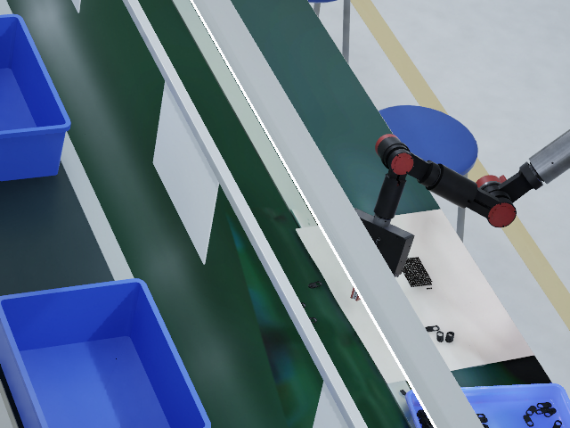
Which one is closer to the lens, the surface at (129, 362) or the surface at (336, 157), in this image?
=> surface at (129, 362)
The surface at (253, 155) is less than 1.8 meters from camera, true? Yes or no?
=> No
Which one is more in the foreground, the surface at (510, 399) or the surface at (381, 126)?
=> surface at (510, 399)
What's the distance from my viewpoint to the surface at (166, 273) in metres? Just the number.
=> 4.17
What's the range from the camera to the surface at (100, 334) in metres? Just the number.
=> 3.97
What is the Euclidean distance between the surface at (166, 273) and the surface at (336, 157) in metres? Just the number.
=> 0.58
